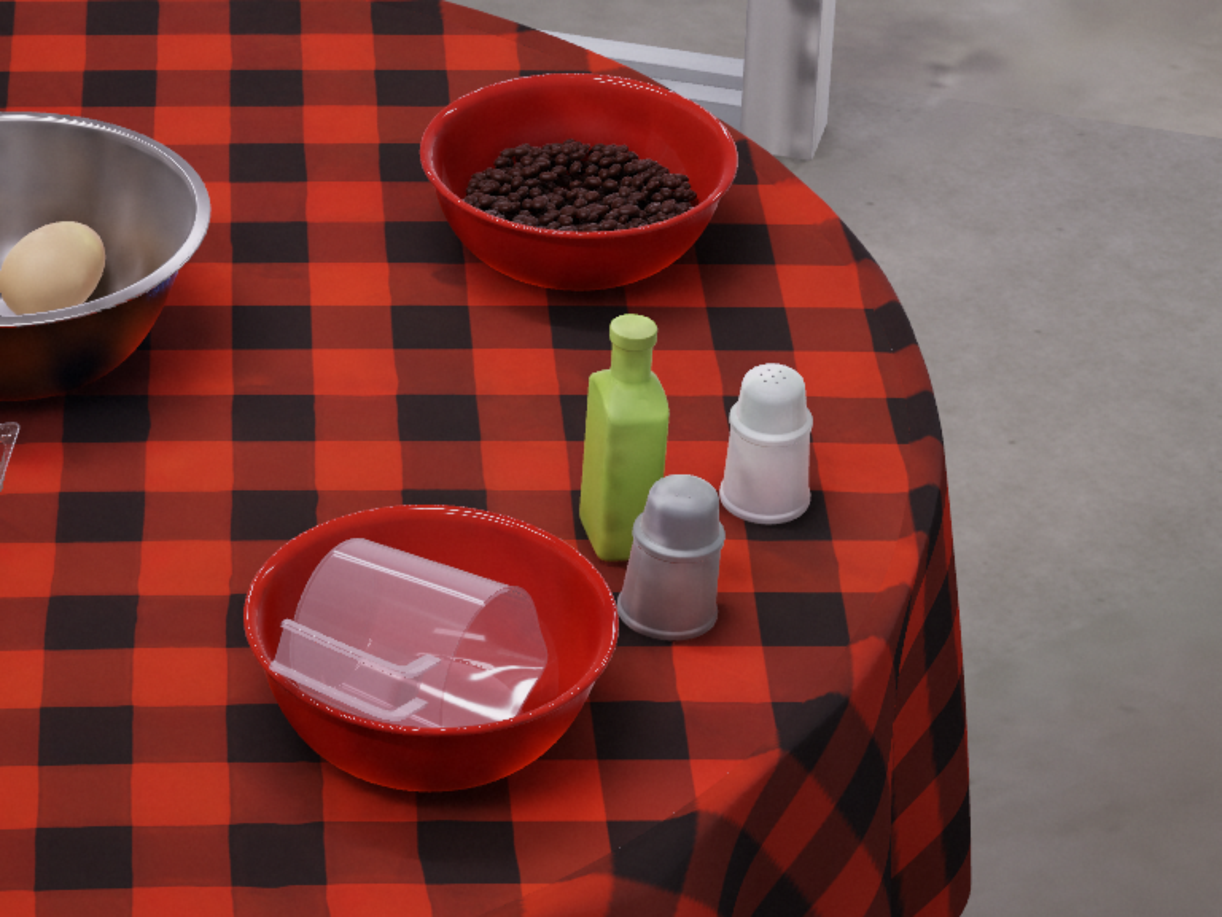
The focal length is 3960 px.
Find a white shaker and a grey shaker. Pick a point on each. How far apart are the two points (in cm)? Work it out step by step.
White shaker: pixel (772, 416), depth ≈ 183.7 cm
Grey shaker: pixel (670, 543), depth ≈ 176.5 cm
Offset in the image plane ≈ 7.5 cm
Depth offset = 183.7 − 176.5 = 7.2 cm
Total distance = √(offset in the image plane² + depth offset²) = √(7.5² + 7.2²) = 10.4 cm
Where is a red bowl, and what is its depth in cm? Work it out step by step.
Pixel: (486, 126)
Edges: (431, 182), (731, 182)
Apparent size = 731 − 431 = 300 px
Real size ≈ 15.3 cm
Depth = focal length × real size / apparent size = 3960 × 15.3 / 300 = 202.0 cm
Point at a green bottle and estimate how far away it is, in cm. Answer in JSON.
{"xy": [630, 421], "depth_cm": 179.4}
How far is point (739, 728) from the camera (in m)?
1.743
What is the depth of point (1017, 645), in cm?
300.7
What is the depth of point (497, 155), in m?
2.094
